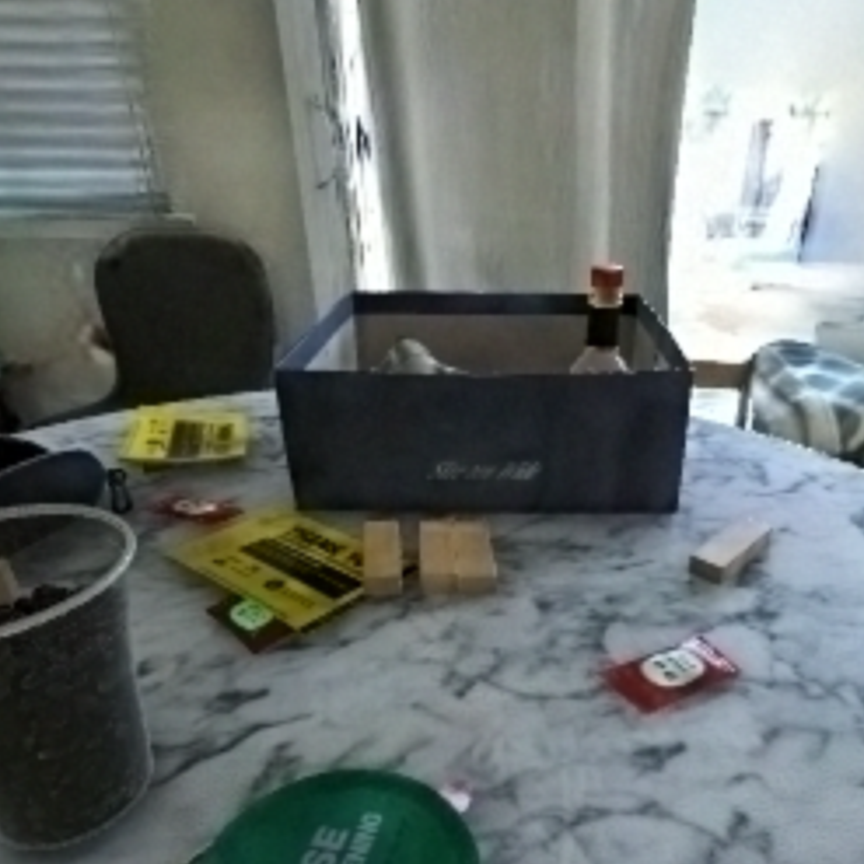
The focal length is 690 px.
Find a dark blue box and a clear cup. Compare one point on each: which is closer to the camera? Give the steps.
Dark blue box: at (508, 425), depth ~ 50.6 cm
Clear cup: at (43, 697), depth ~ 25.3 cm
Compare the depths: 25.3 < 50.6
Answer: clear cup
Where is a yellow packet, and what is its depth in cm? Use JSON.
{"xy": [313, 575], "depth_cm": 46.5}
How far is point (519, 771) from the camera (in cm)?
33.0
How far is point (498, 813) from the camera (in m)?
0.309
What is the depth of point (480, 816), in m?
0.308
